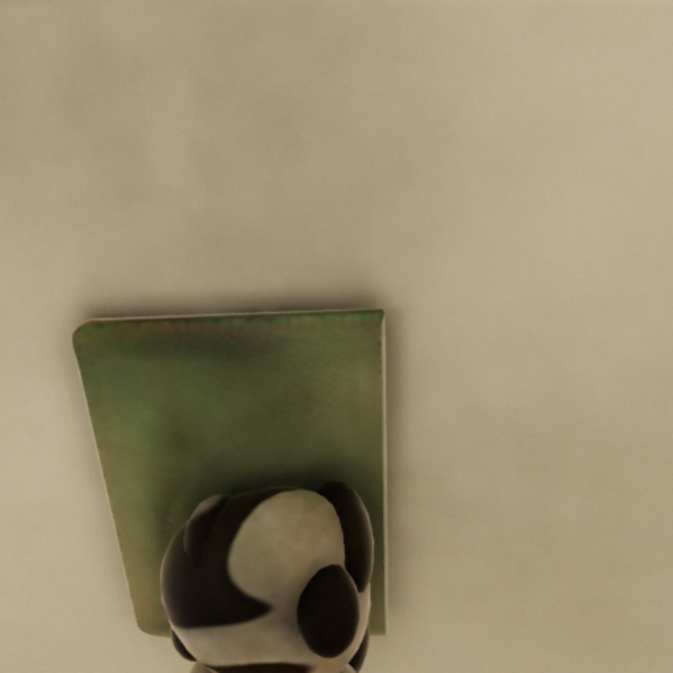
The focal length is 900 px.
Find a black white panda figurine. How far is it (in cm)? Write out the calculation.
Location: (292, 553)
Endpoints: (160, 576), (370, 576)
Apparent span = 370 - 160 = 210 px
True span ≈ 3.1 cm
Distance from the camera = focal length * true span / apparent span = 900 * 3.1 / 210 = 13.3 cm
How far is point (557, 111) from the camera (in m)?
0.11
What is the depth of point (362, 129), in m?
0.11
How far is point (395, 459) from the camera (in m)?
0.15
